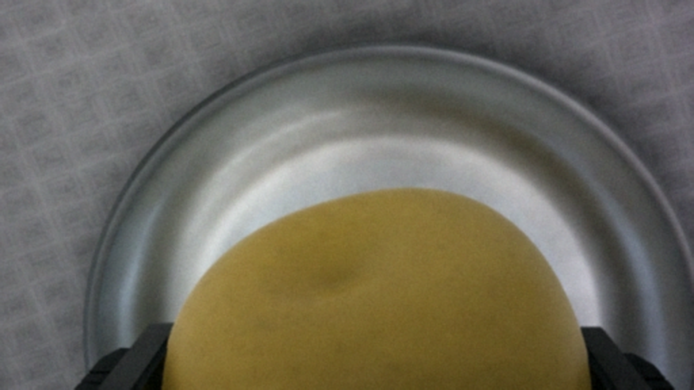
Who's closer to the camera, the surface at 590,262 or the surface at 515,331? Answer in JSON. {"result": "surface at 515,331"}
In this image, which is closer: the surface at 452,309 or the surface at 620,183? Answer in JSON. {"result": "surface at 452,309"}
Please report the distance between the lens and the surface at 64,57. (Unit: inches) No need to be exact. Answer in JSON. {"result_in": 7}
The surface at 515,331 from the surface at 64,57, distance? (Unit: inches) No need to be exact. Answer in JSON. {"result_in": 5}
